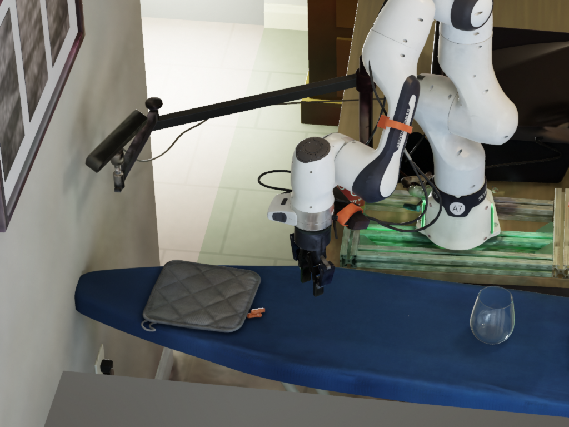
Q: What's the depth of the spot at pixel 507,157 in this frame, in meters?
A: 4.94
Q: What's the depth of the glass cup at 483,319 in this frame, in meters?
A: 4.38
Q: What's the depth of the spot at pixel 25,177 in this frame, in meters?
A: 4.01
